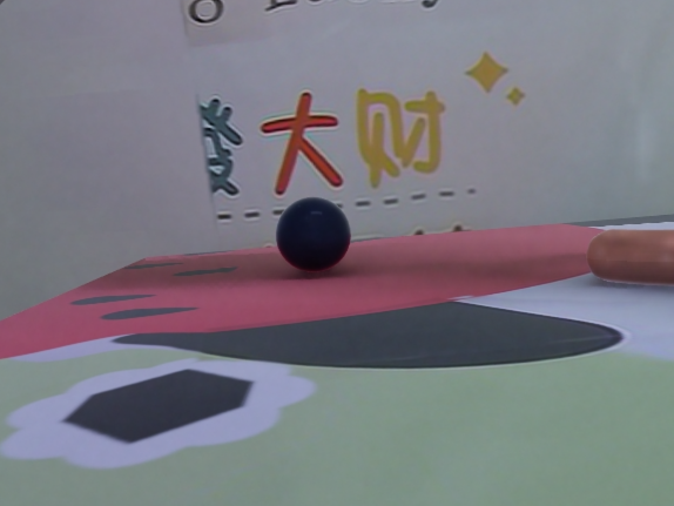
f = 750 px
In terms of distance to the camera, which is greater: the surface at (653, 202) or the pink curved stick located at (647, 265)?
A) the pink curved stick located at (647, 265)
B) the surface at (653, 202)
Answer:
B
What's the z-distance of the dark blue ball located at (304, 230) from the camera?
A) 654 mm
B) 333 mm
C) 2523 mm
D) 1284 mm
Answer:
B
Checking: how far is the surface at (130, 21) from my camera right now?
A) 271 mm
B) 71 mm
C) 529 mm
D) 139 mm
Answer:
C
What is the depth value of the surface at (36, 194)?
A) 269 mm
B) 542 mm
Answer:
B
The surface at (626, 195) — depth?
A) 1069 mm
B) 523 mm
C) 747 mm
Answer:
B
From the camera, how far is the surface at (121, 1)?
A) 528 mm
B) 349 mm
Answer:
A
